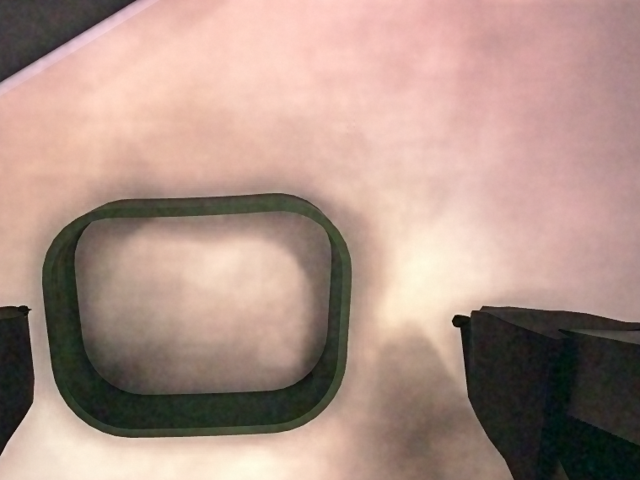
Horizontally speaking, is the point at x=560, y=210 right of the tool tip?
yes

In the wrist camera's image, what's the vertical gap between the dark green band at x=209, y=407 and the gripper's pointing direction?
down 2.0cm

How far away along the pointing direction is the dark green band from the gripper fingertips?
1.1cm

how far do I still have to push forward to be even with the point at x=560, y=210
2.7cm

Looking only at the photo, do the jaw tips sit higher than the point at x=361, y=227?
no

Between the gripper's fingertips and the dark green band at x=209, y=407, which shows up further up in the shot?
the gripper's fingertips

